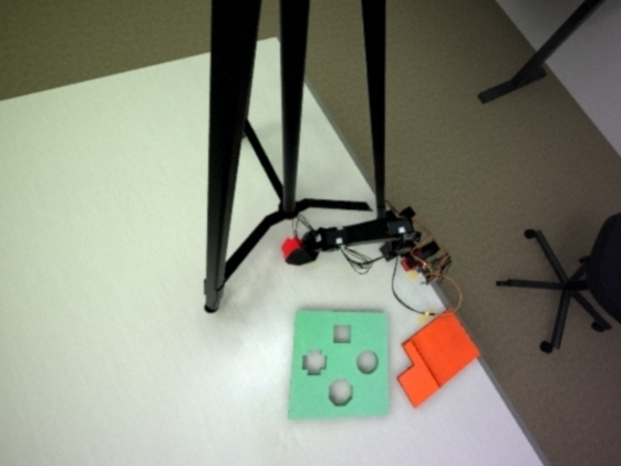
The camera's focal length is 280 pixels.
<question>Identify the one closer to the camera: the green board at (300, 401) or point (620, 442).</question>
<answer>green board at (300, 401)</answer>
<question>What's the camera depth reading for point (561, 262) in cm? A rough figure will do. Digits only.</question>
<answer>140</answer>
<question>Depth comparison between the orange stepped block at (434, 356) and point (1, 99): which is farther?</question>
<answer>point (1, 99)</answer>
